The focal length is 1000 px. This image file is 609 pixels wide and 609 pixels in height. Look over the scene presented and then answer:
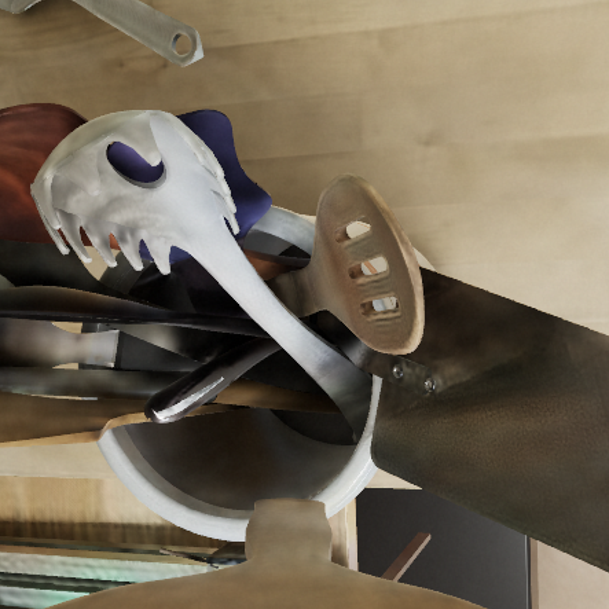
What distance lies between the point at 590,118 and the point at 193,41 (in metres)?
0.21

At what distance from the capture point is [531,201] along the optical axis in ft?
1.77

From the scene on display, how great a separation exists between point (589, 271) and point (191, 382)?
9.13 inches

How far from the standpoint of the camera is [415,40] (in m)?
0.55

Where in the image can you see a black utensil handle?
[211, 375]

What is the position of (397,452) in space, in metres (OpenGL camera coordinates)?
(0.036, -0.056, -0.379)

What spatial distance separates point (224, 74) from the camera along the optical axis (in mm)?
590

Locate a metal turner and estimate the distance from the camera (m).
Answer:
(593, 428), 0.317 m

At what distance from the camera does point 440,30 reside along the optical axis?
0.55 m

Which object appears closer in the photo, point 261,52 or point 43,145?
point 43,145

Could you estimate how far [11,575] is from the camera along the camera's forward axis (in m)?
0.70

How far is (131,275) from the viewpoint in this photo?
42.6 cm

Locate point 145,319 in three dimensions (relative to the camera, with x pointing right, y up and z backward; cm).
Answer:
(-6.0, -0.6, -37.4)

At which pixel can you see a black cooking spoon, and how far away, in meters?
(43, 300), 0.349 meters

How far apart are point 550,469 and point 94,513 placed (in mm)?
455

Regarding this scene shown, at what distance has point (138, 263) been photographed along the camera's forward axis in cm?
33.8

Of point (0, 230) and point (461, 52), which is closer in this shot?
point (0, 230)

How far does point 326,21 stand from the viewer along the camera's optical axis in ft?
1.86

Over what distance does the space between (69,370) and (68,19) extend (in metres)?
0.29

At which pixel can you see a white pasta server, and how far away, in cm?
(200,179), 34.0 cm
